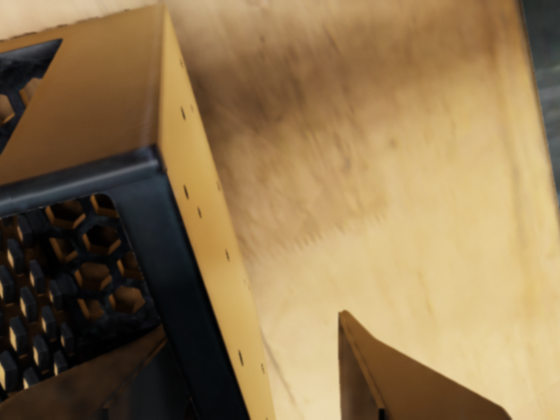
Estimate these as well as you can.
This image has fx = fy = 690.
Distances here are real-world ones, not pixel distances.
Operator: Based on this photo, what's the distance between pixel (532, 82) and pixel (319, 46)?
Robot: Roughly 0.087 m.
Operator: How much depth separates pixel (145, 387) from pixel (532, 82)?
Robot: 0.127 m.
Operator: Compare the depth of pixel (410, 41) and pixel (265, 355); which is closer to the camera?
Robot: pixel (410, 41)
Operator: What's the depth to pixel (319, 46)?
Robot: About 0.255 m.
